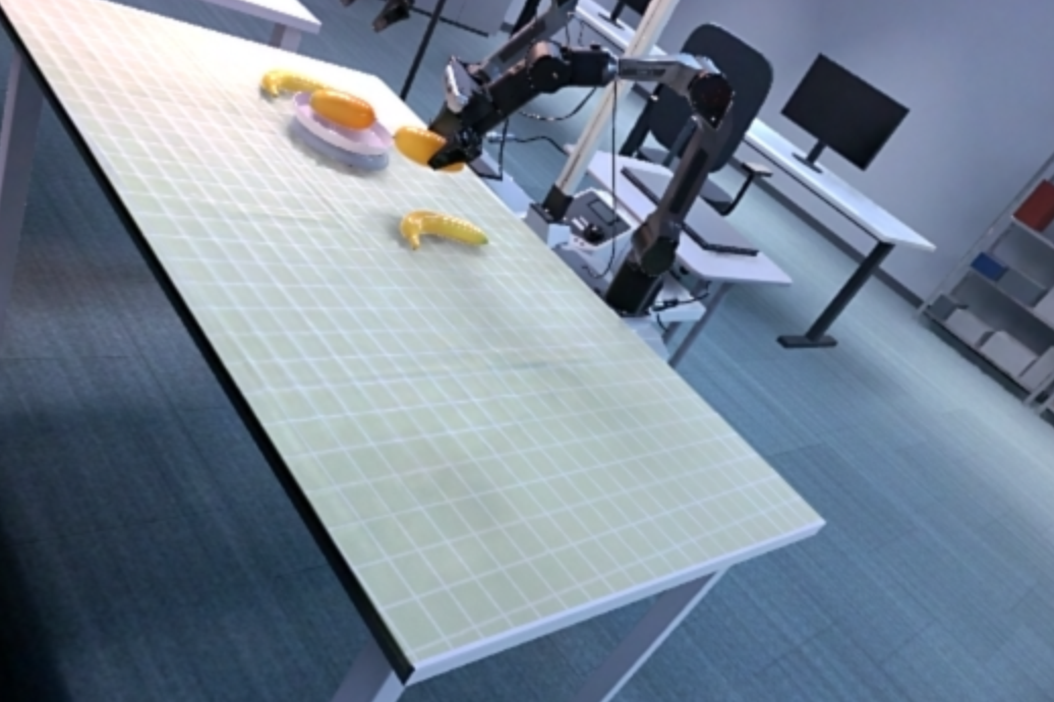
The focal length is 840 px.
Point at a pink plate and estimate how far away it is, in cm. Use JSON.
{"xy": [363, 141], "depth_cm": 149.8}
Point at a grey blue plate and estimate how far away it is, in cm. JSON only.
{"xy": [371, 159], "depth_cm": 146.9}
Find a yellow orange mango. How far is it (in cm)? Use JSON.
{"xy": [416, 143], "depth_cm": 133.3}
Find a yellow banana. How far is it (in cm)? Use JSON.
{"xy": [446, 228], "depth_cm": 138.1}
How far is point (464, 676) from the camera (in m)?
1.711
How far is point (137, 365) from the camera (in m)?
1.955
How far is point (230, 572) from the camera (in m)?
1.633
